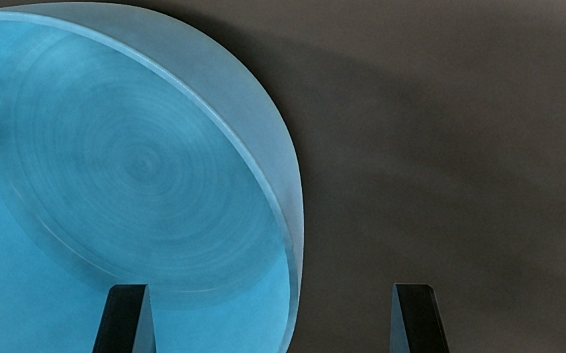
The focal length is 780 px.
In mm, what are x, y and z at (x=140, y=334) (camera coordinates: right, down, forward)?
(-25, 28, 141)

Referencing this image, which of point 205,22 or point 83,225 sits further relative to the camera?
point 83,225

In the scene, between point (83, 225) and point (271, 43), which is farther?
point (83, 225)

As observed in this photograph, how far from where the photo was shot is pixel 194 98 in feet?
0.518

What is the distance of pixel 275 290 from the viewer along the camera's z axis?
0.214 metres

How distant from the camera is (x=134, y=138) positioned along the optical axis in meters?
0.223

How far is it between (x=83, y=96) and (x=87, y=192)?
32 mm

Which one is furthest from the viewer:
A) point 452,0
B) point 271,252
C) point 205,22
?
point 271,252

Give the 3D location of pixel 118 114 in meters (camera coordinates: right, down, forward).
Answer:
(-0.046, -0.018, 0.221)

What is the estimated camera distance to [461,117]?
196mm

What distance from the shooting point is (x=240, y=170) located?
21.8 cm

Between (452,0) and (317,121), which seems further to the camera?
(317,121)

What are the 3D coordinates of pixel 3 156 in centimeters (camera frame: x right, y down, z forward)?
(-8.5, -0.6, 23.9)

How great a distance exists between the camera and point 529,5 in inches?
6.97

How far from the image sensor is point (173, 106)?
0.214 m

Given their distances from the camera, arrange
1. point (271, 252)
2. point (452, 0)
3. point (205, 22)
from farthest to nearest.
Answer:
point (271, 252) → point (205, 22) → point (452, 0)

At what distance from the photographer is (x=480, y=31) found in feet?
0.602

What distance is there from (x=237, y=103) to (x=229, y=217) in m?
0.063

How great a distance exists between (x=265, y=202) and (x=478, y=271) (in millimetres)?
62

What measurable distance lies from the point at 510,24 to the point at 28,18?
107mm

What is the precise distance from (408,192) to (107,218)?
0.306 feet

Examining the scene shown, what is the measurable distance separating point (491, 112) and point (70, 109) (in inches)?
4.63

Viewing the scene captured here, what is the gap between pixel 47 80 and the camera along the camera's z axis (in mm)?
223
